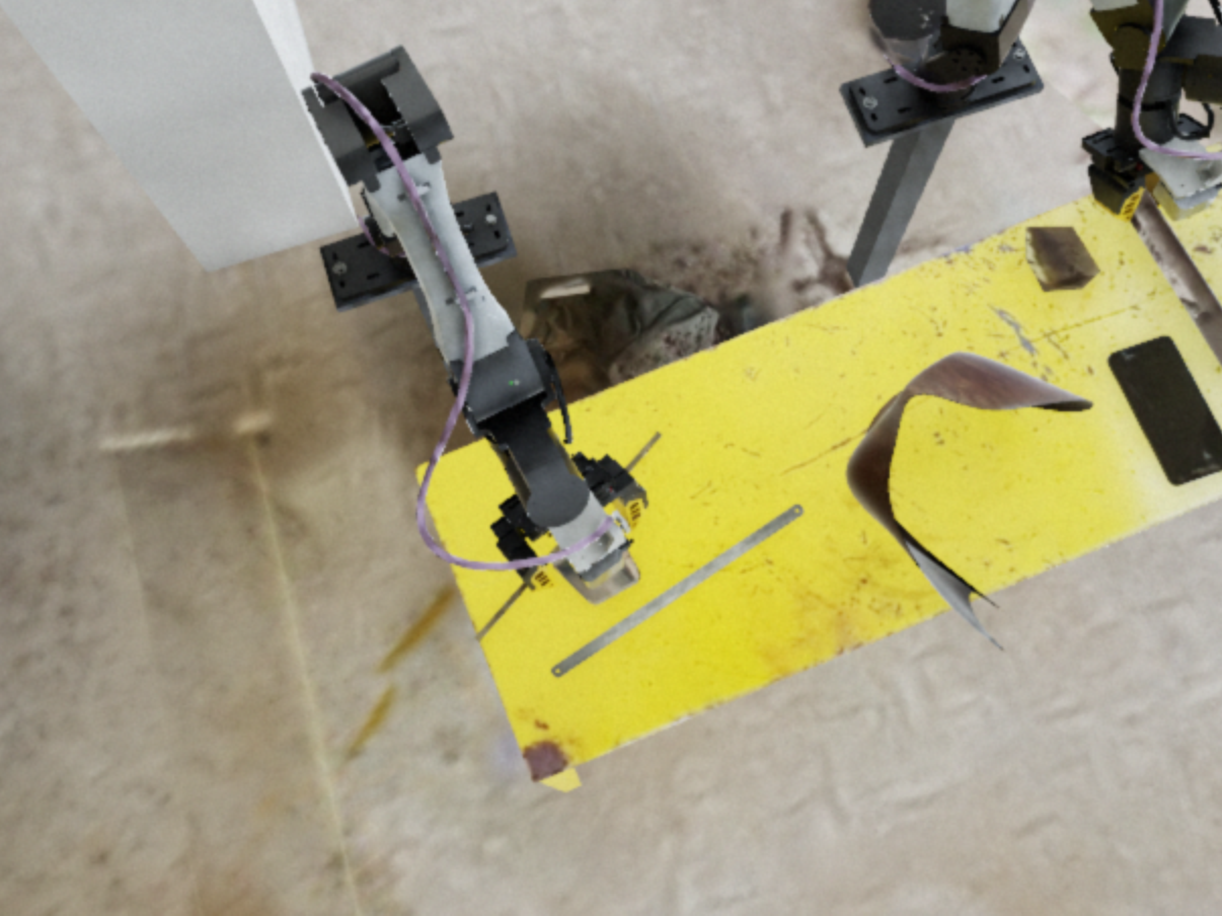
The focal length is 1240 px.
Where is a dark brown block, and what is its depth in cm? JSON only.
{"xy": [1050, 260], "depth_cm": 129.3}
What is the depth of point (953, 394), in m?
1.130
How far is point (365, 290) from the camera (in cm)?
136.4
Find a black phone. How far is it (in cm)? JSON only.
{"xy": [1156, 396], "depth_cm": 126.3}
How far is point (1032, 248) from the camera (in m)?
1.315
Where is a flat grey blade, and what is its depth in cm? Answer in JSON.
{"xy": [598, 643], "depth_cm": 123.8}
